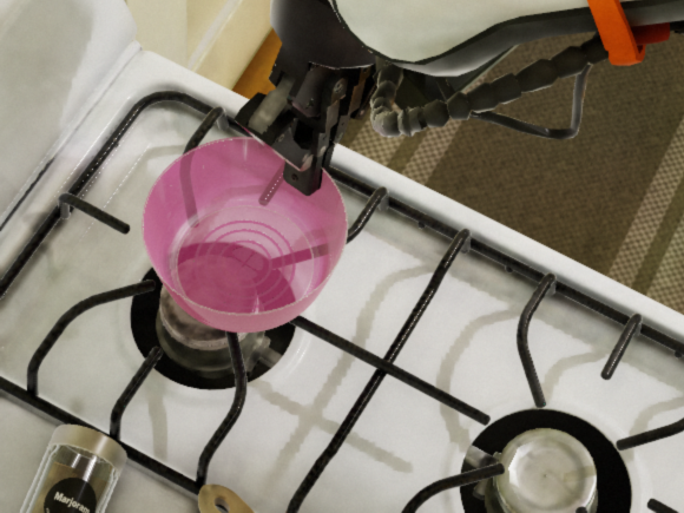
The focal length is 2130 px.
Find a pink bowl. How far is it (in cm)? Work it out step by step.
Pixel: (177, 216)
Edges: (147, 195), (331, 274)
Apparent size = sqrt((331 - 147)**2 + (274 - 195)**2) = 200 px
Real size ~ 11.8 cm
Distance from the camera = focal length * real size / apparent size = 2130 * 11.8 / 200 = 125.7 cm
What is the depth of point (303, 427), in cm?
127.2
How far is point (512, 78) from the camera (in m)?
0.923
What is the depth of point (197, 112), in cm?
136.6
